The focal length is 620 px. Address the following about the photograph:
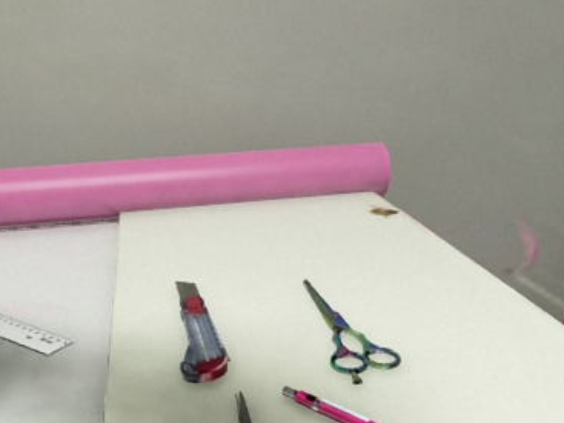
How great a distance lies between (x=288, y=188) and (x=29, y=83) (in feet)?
1.804

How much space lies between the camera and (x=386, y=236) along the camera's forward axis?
2.557 feet

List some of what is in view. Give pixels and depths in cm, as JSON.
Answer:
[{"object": "iridescent scissors", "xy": [338, 323], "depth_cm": 54.3}]

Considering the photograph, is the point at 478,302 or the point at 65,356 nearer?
the point at 65,356

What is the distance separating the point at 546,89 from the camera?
4.455 ft

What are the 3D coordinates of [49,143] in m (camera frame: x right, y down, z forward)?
(-0.450, -0.130, 1.170)

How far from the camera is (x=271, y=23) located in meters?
1.203

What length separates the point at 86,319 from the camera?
1.971 ft

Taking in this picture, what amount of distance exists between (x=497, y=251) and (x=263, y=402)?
1120 mm

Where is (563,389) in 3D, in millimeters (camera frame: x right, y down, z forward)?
(199, 129, 455)

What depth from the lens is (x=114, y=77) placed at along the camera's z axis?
1.165 metres

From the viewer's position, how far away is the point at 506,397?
0.444 m

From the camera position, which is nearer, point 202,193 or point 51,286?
point 51,286

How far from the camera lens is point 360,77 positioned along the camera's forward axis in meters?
1.268

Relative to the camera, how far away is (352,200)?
93.2 cm

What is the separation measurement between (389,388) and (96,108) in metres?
0.900

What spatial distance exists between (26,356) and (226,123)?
77.7 cm
